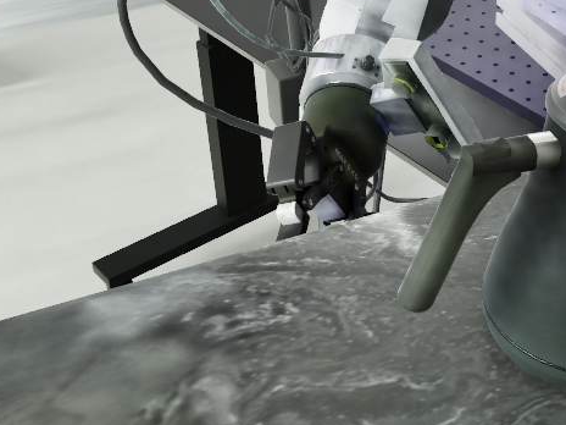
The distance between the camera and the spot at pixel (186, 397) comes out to 68 cm.
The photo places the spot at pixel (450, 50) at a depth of 123 cm.
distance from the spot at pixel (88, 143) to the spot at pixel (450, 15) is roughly 142 cm
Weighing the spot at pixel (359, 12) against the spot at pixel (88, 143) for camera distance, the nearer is the spot at pixel (359, 12).
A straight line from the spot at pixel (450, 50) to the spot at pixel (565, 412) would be 66 cm long.
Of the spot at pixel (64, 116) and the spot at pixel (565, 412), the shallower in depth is the spot at pixel (565, 412).
